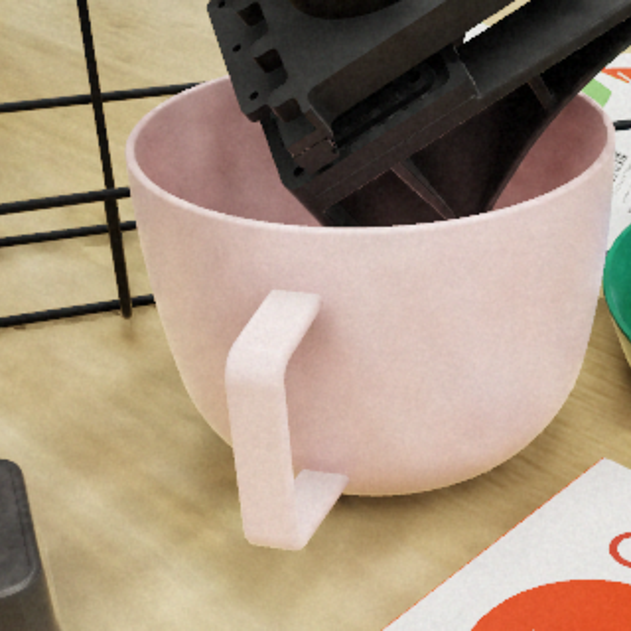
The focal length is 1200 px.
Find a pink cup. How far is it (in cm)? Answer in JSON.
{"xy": [318, 312], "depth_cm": 26.9}
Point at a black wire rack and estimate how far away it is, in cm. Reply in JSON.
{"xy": [107, 194], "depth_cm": 36.6}
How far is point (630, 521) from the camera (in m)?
0.292
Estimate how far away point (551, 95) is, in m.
0.291
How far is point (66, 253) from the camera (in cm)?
44.7
